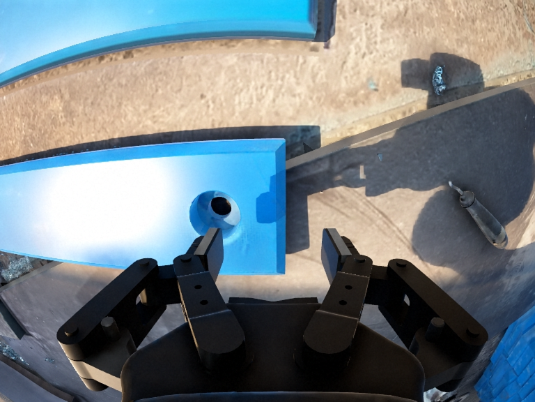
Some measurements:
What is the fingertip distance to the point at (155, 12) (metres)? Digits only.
0.187
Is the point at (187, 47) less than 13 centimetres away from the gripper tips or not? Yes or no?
No
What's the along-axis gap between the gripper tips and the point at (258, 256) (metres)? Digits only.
0.038
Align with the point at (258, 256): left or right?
left
